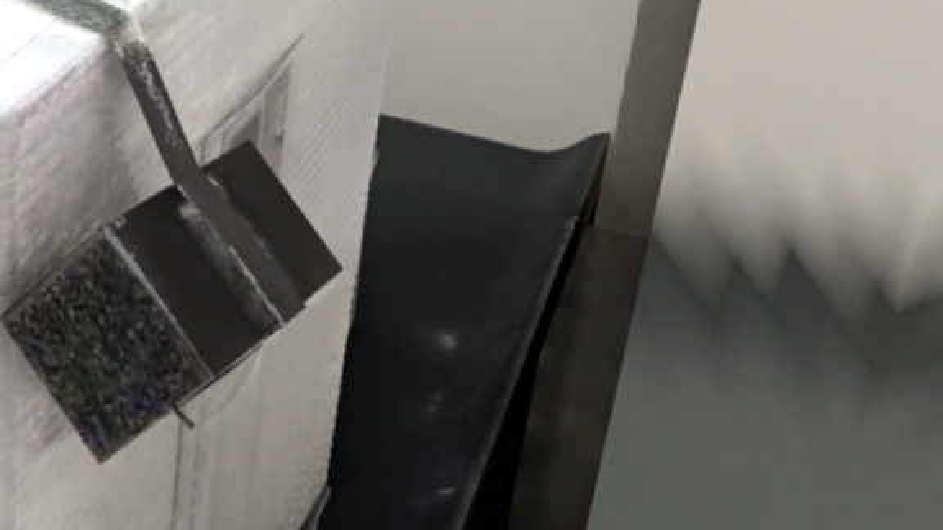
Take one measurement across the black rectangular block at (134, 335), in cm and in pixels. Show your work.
True span ≈ 6.9 cm
Endpoints: (52, 396), (235, 261)
Span in the image = √((235 - 52)² + (396 - 261)²) = 227 px
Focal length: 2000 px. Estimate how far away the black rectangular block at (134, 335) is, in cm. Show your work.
Depth = focal length × true span / span in the image = 2000 × 6.9 / 227 = 60.8 cm
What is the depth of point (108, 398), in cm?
60.1
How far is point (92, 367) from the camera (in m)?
0.601
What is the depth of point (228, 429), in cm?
84.3
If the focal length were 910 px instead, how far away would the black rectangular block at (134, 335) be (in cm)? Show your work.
Depth = focal length × true span / span in the image = 910 × 6.9 / 227 = 27.7 cm
